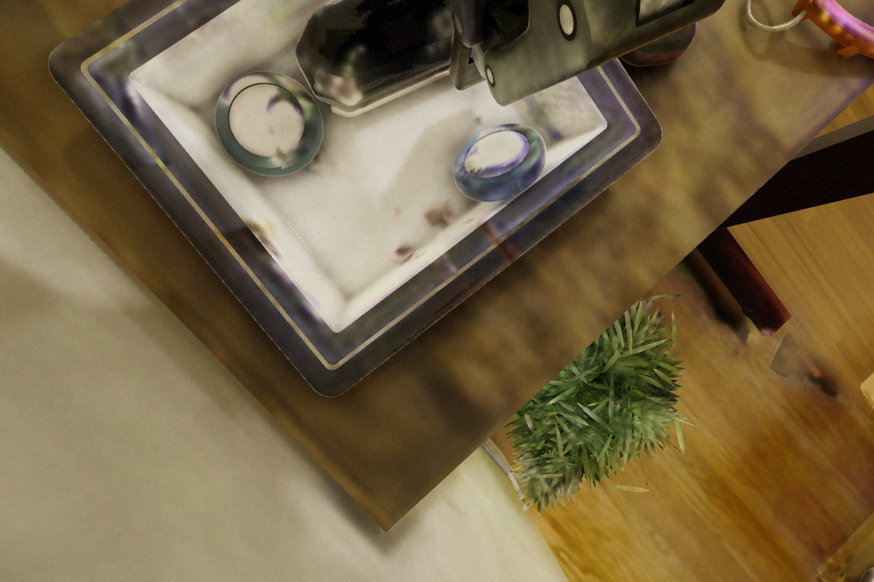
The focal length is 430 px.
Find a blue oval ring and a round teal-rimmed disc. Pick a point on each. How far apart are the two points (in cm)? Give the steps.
Blue oval ring: pixel (496, 165), depth: about 15.9 cm
Round teal-rimmed disc: pixel (270, 111), depth: about 15.8 cm
Gap in the image plane: about 8.4 cm
Depth gap = 15.9 - 15.8 = 0.1 cm
Distance = sqrt(gap in the image plane^2 + depth gap^2) = sqrt(8.4^2 + 0.1^2) = 8.4 cm
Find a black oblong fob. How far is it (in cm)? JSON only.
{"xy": [355, 61], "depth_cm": 15.6}
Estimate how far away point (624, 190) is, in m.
0.195
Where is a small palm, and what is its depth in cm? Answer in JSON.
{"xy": [572, 393], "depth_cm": 60.0}
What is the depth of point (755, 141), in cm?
20.3
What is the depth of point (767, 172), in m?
0.205
